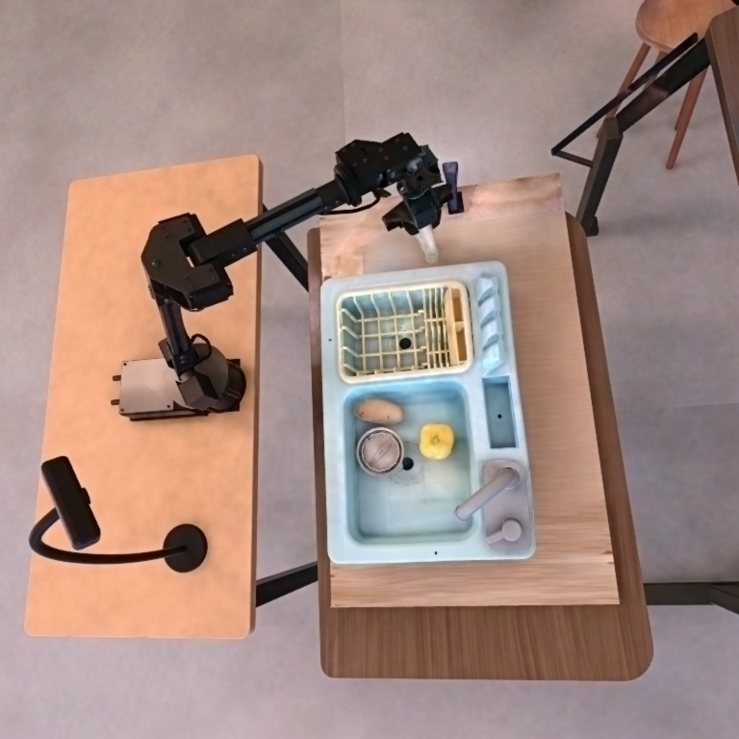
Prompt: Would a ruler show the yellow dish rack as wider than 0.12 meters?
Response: Yes

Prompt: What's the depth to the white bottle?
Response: Around 0.817 meters

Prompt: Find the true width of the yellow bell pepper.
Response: Around 0.042 meters

